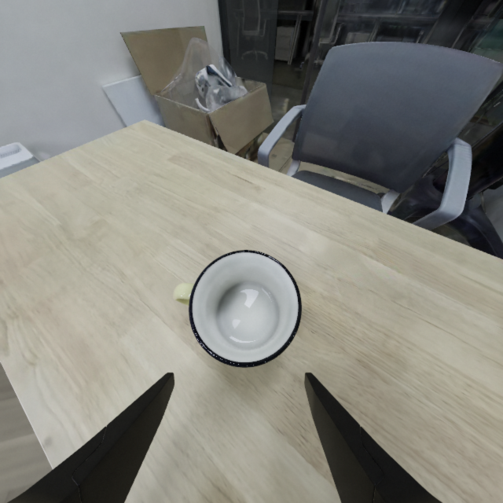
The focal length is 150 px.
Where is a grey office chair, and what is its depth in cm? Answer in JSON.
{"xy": [414, 88], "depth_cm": 45.7}
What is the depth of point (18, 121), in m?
0.837
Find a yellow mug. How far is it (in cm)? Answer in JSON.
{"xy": [243, 303], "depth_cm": 20.0}
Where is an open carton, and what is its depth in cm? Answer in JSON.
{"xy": [191, 88], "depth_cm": 120.8}
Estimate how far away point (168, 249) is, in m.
0.256
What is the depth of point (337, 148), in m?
0.635
